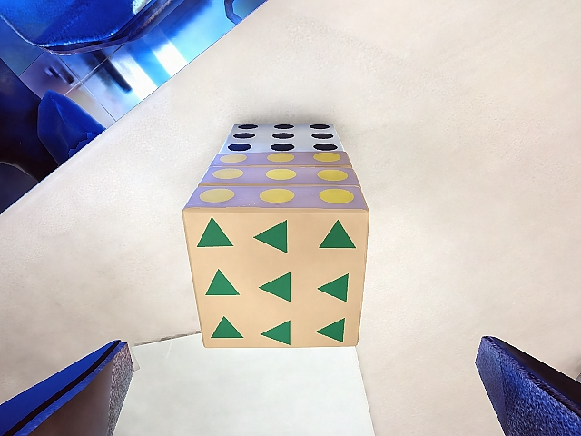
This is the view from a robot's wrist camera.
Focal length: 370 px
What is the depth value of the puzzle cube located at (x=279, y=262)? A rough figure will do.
~12cm
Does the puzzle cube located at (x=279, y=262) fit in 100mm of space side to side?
Yep
